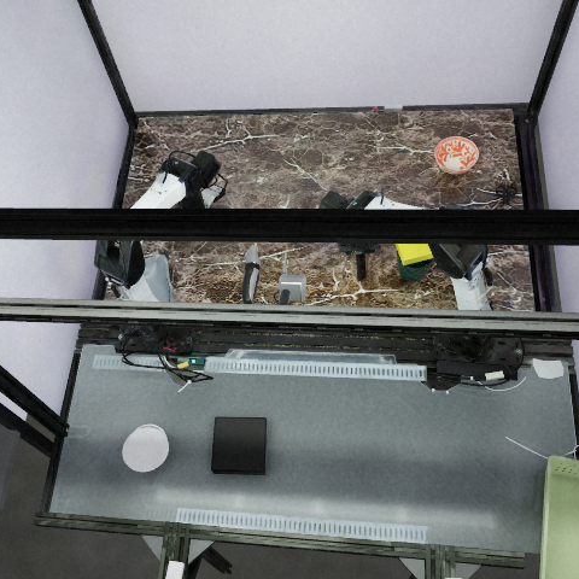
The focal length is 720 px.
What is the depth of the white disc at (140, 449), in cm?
172.8
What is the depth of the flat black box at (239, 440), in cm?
166.7
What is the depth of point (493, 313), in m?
1.026
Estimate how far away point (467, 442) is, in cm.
164.5
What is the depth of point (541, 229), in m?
0.787
